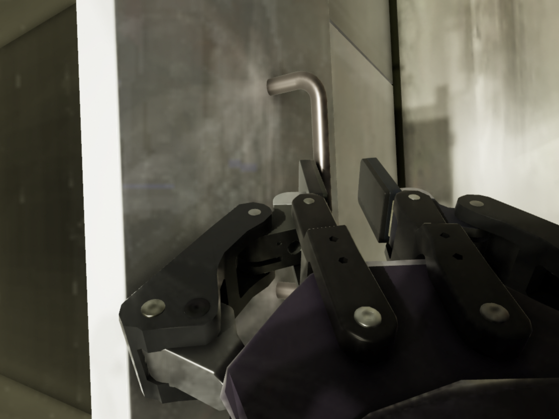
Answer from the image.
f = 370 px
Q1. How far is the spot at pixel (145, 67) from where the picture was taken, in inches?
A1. 4.5 in

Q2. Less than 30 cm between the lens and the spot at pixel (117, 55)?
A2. Yes

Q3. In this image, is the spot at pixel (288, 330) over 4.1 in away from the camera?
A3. No

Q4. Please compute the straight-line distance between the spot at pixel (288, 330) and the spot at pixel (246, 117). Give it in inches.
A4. 4.2 in

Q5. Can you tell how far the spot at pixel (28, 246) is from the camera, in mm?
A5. 419 mm

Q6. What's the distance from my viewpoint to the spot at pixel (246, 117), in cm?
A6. 16.2 cm

